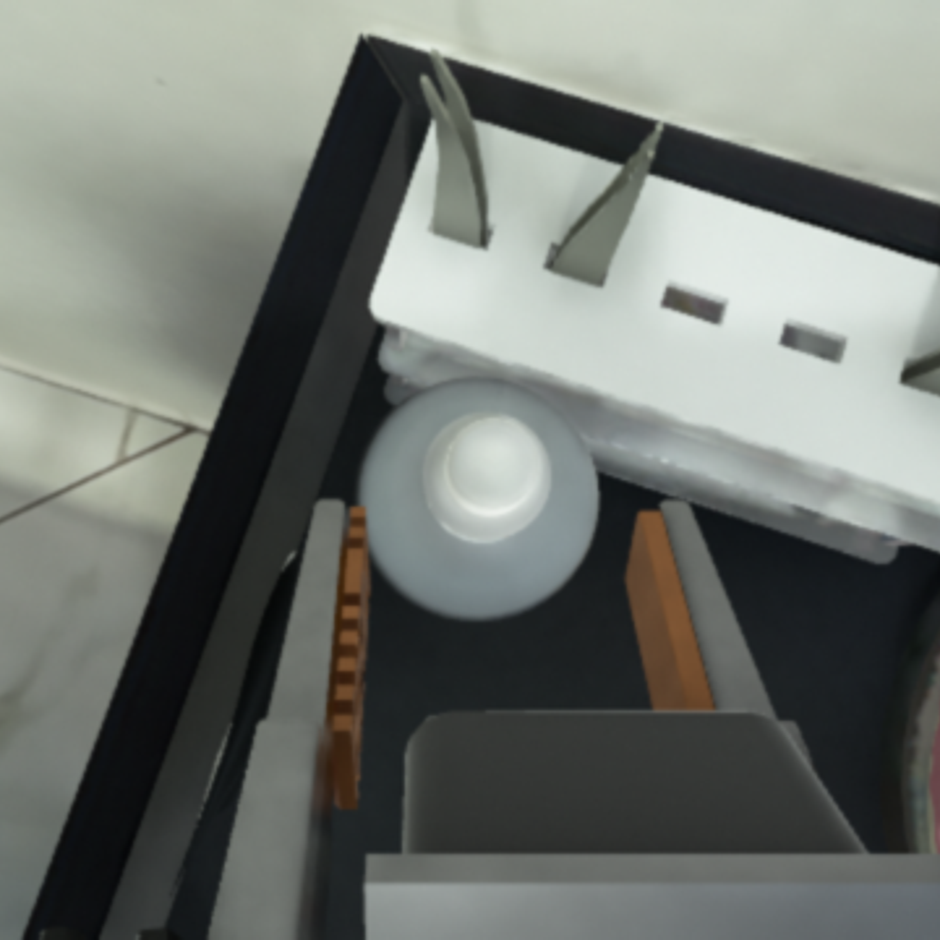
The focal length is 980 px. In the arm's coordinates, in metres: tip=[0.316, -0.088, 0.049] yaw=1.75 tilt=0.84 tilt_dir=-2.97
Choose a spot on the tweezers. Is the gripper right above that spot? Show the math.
Tweezers: pixel (466, 215)
Going straight down, the gripper lands at: (487, 553)
Gap right in the picture ≈ -0.004 m
Gap up in the picture ≈ 0.056 m
Picture right, in the arm's axes = (cos(yaw), sin(yaw)) = (cos(1.75), sin(1.75)) = (-0.178, 0.984)
Picture up, in the arm's axes = (-sin(yaw), cos(yaw)) = (-0.984, -0.178)
Move = gap right × picture right + gap up × picture up = -0.004 × (-0.178, 0.984) + 0.056 × (-0.984, -0.178) = (-0.054, -0.014) m
Target = tip + move = (0.316, -0.088) + (-0.054, -0.014) = (0.262, -0.102) m
Length of the move = √((-0.054)² + (-0.014)²) = 0.056 m
Lined up (within 0.02 m)? 0.056 ≥ 0.02, so no
